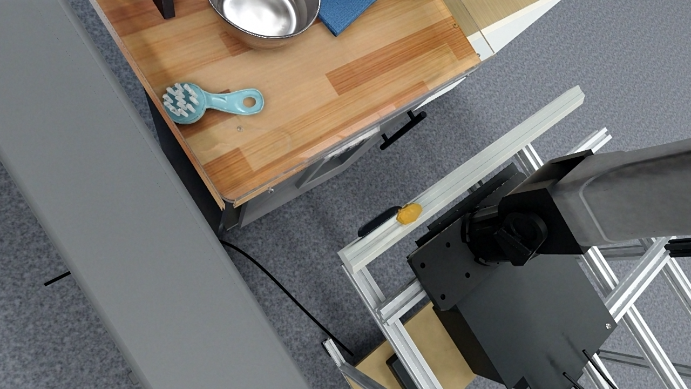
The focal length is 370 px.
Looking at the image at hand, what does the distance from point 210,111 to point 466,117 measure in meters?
1.036

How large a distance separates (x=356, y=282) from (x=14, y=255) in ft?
2.638

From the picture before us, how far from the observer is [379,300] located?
429 millimetres

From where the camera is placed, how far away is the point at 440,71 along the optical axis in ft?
1.597

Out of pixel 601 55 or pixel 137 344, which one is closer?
pixel 137 344

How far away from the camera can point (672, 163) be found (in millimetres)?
227

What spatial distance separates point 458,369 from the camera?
3.142 feet

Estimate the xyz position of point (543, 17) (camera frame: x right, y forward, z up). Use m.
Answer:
(0.780, 1.477, 0.699)

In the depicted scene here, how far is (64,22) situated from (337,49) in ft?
1.119

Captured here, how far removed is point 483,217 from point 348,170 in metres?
0.694

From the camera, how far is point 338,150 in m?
0.546

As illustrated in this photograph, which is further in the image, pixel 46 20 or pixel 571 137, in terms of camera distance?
pixel 571 137

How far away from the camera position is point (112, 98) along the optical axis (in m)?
0.134

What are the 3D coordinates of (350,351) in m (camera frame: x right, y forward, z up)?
(0.012, 0.961, -0.404)

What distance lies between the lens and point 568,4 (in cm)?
154.2

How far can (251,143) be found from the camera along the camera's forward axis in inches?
15.28

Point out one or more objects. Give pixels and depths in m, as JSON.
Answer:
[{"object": "light blue brush", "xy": [181, 107], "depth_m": 0.352}]

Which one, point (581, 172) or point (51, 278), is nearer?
point (581, 172)
